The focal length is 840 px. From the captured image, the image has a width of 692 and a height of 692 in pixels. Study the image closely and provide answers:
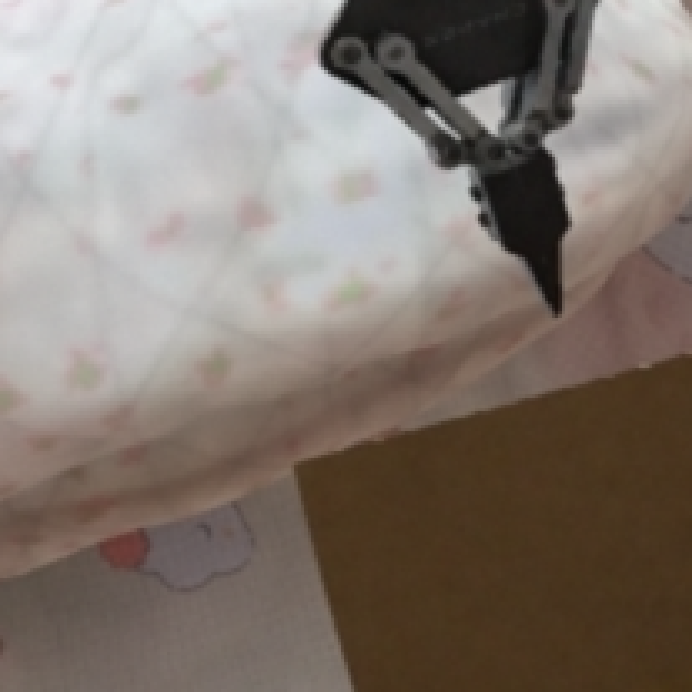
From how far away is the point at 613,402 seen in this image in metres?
0.30

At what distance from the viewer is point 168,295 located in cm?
35.2

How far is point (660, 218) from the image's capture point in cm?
45.0

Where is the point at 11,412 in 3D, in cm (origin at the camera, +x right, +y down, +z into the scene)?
(-15.0, 2.7, 35.5)

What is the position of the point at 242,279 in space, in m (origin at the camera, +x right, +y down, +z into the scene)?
(-0.044, -0.028, 0.357)

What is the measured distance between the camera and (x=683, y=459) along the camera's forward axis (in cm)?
29.4

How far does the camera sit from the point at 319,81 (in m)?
0.38

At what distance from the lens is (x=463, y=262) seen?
38.5cm

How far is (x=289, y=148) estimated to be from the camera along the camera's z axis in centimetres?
35.9

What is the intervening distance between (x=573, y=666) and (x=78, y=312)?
0.798 feet

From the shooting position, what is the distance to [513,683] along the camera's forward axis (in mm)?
284

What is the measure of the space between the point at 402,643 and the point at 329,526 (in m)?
0.05

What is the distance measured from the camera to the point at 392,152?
0.36 metres

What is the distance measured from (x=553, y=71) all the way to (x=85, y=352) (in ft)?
0.72

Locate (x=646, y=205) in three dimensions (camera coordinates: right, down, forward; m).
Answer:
(0.159, -0.077, 0.427)
